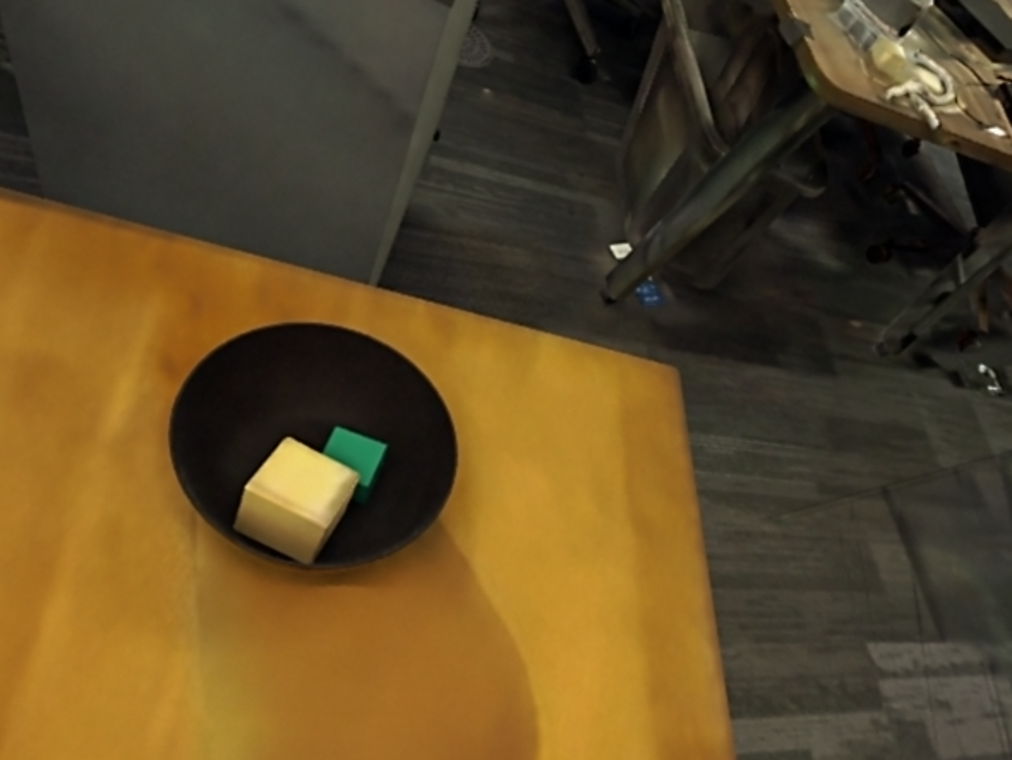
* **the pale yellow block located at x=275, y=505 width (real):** 59 millimetres
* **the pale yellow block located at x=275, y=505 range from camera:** 415 millimetres
